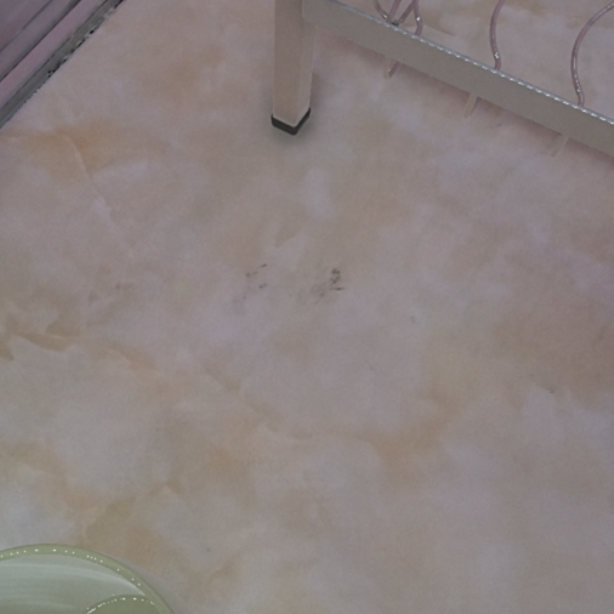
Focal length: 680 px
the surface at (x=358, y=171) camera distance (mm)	306
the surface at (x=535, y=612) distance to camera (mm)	243
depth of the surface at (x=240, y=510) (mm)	252
